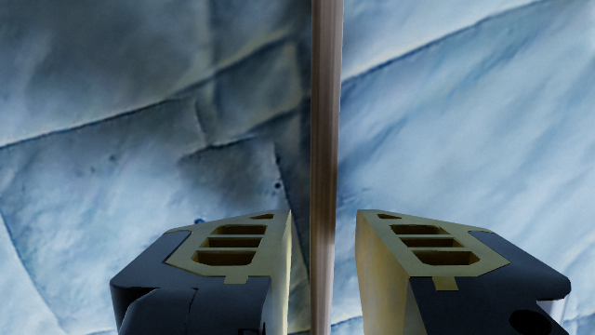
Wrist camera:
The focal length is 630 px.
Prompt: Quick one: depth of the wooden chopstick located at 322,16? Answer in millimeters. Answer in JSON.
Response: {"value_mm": 135}

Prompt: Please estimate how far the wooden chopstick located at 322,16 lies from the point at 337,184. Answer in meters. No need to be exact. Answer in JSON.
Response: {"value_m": 0.04}

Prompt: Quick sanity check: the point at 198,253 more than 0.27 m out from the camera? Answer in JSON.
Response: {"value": false}

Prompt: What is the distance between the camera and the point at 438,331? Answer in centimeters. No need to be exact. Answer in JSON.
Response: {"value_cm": 9}

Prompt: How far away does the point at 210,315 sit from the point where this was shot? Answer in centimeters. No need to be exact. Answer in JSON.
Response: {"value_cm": 8}

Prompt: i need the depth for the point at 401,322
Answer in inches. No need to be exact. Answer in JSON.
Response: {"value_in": 4}

